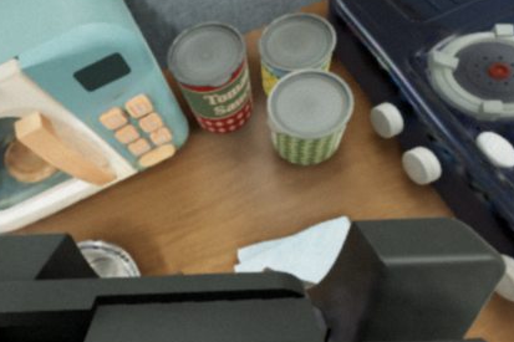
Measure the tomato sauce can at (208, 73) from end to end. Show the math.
Real span ≈ 9.7 cm
Edges: (202, 22), (215, 132)
Span in the image = √((215 - 202)² + (132 - 22)²) = 111 px
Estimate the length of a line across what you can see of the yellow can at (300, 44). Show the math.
Real span ≈ 6.5 cm
Edges: (261, 62), (334, 30)
Span in the image = √((334 - 261)² + (62 - 30)²) = 80 px
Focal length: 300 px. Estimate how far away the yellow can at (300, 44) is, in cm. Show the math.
Distance from the camera = focal length · real span / span in the image = 300 · 6.5 / 80 = 24.4 cm
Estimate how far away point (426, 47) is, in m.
0.239
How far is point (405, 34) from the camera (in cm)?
24.5
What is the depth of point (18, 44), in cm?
16.6
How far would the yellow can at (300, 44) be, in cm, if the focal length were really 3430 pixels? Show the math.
Distance from the camera = focal length · real span / span in the image = 3430 · 6.5 / 80 = 278.7 cm
